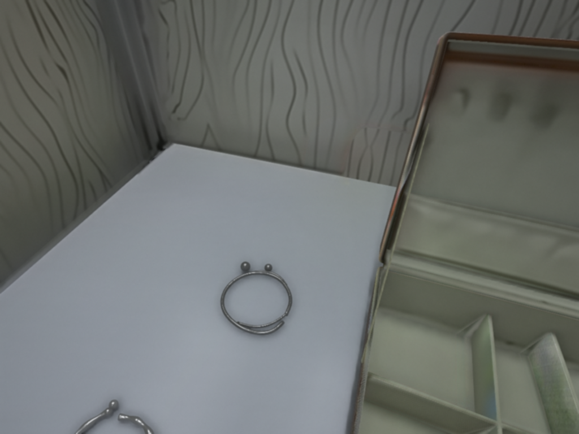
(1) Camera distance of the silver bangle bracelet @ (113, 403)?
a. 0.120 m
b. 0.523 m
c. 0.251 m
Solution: c
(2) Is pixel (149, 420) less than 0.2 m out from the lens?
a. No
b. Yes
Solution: a
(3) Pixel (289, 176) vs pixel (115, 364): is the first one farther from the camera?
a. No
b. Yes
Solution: b
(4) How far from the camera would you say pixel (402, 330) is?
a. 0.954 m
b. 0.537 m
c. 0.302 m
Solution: c
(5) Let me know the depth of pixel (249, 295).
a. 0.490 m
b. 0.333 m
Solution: b
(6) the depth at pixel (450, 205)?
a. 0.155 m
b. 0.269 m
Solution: b
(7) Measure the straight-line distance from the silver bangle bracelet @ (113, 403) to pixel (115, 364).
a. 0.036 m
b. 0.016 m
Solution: a
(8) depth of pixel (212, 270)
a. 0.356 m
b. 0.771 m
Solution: a
